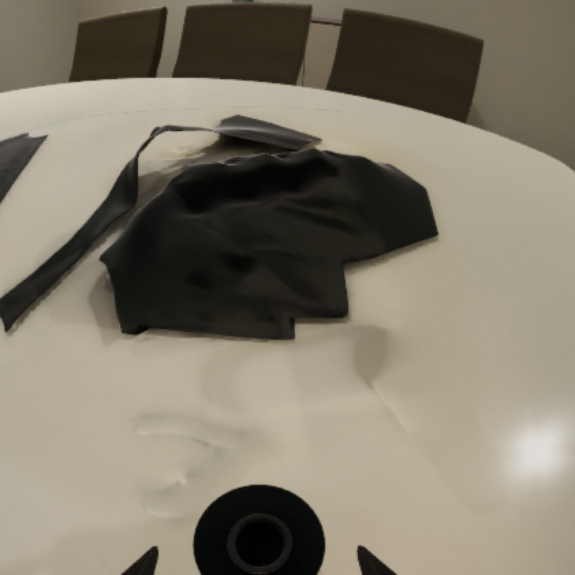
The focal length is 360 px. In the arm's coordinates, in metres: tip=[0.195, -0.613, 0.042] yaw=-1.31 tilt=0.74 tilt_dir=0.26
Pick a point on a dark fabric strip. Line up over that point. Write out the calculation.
Dark fabric strip: at (17, 305)
Where the gripper would land: (256, 551)
Gap right in the picture ≈ -0.246 m
Gap up in the picture ≈ 0.201 m
Picture right, in the arm's axes = (cos(yaw), sin(yaw)) = (cos(-1.31), sin(-1.31)) = (0.258, -0.966)
Picture up, in the arm's axes = (-sin(yaw), cos(yaw)) = (0.966, 0.258)
Move = gap right × picture right + gap up × picture up = -0.246 × (0.258, -0.966) + 0.201 × (0.966, 0.258) = (0.131, 0.289) m
Target = tip + move = (0.195, -0.613) + (0.131, 0.289) = (0.326, -0.324) m
Length of the move = √(0.131² + 0.289²) = 0.317 m
Lined up to begin with (within 0.02 m)? 0.317 ≥ 0.02, so no
